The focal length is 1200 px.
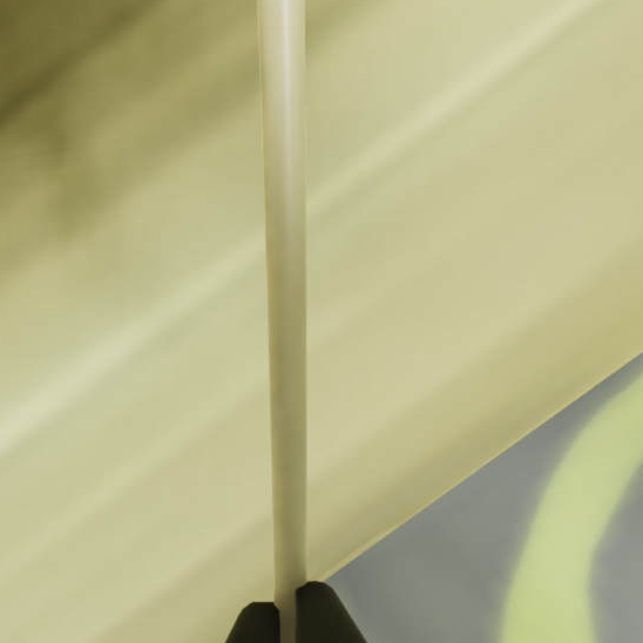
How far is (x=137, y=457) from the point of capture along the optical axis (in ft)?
0.734

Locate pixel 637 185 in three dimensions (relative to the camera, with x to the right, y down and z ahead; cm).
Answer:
(6.0, -2.6, 23.3)

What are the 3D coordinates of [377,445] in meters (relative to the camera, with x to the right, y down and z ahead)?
(0.011, 0.026, 0.251)

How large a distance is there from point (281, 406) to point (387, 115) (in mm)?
112

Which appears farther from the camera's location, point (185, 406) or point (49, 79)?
point (185, 406)

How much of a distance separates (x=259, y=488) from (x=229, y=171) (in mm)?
78

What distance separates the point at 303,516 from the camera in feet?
0.334

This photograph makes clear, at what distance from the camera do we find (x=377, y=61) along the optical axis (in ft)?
0.623

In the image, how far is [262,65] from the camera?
0.254ft

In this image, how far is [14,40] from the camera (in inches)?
6.40

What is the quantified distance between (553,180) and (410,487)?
78 millimetres

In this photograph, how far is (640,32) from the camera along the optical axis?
20.9 cm

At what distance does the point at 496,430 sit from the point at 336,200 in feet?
0.271

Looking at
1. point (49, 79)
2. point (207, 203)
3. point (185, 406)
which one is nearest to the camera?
point (49, 79)

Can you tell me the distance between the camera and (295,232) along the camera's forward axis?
85mm

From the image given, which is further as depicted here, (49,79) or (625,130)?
(625,130)

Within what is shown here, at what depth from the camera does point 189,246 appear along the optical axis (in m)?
0.198

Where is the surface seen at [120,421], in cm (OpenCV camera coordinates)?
(-3.7, 1.8, 21.6)

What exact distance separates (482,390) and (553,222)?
42 mm

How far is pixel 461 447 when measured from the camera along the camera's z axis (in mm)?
263

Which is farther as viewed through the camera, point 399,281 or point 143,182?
point 399,281

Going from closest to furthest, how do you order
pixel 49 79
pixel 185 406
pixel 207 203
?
1. pixel 49 79
2. pixel 207 203
3. pixel 185 406
